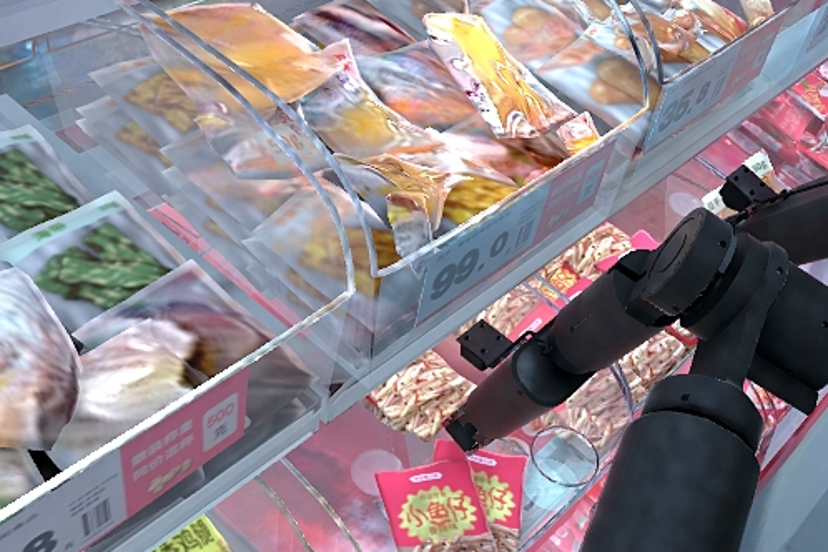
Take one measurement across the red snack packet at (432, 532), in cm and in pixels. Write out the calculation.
Actual size ≈ 7.5 cm
Edges: (394, 543), (486, 517)
Size in the image = sqrt((486 - 394)^2 + (543 - 517)^2) = 96 px
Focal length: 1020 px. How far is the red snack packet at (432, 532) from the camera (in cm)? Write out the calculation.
Depth = focal length * actual size / size in the image = 1020 * 7.5 / 96 = 79.7 cm
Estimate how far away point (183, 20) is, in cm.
58.7
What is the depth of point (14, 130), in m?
0.591
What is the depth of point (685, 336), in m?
0.941
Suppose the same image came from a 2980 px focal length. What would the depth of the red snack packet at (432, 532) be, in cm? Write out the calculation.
Depth = focal length * actual size / size in the image = 2980 * 7.5 / 96 = 232.8 cm
